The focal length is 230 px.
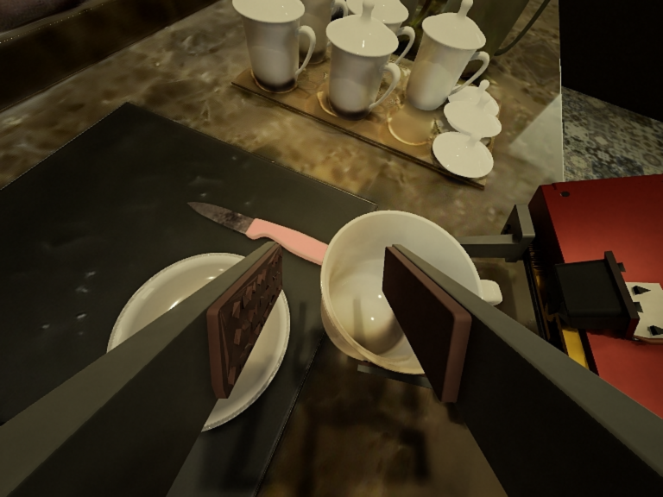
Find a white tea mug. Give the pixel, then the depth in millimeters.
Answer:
(357, 89), 331 millimeters

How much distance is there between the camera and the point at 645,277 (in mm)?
111

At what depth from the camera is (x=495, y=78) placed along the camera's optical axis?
51.1 cm

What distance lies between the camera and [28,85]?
1.086 feet

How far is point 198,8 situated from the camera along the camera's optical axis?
1.611ft

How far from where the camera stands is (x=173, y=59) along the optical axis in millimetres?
412

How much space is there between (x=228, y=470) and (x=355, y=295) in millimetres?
169

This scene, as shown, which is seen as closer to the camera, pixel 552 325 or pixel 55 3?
pixel 552 325

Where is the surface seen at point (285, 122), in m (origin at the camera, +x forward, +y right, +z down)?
(0.372, -0.074, -0.202)

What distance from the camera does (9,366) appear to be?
0.194 m

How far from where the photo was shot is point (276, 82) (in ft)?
1.231

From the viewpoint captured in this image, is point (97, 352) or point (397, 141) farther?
point (397, 141)

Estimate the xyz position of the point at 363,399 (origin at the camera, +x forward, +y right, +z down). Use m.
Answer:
(0.218, 0.030, 0.142)

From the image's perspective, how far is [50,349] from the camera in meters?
0.203

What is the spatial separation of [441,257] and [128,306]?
0.259m

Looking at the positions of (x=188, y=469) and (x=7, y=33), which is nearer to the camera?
(x=188, y=469)

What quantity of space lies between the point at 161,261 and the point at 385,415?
0.273 metres

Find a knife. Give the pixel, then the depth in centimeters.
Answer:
[284, 235], 26.5 centimeters

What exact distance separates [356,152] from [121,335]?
35.2 cm
